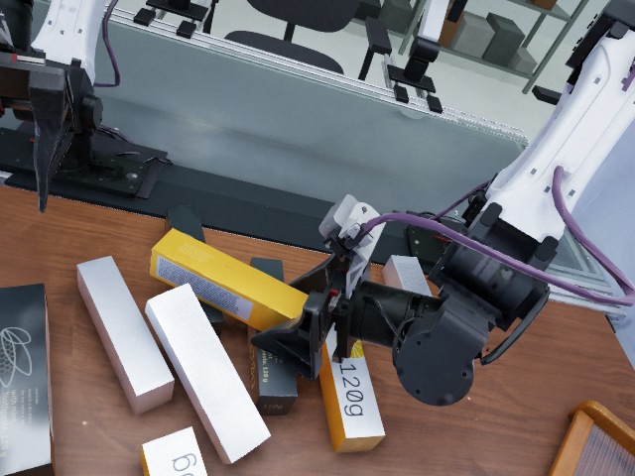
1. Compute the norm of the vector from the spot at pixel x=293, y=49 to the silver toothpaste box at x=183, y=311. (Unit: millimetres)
1628
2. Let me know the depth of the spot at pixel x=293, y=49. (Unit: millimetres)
1847
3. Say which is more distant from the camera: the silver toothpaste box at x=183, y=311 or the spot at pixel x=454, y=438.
spot at pixel x=454, y=438
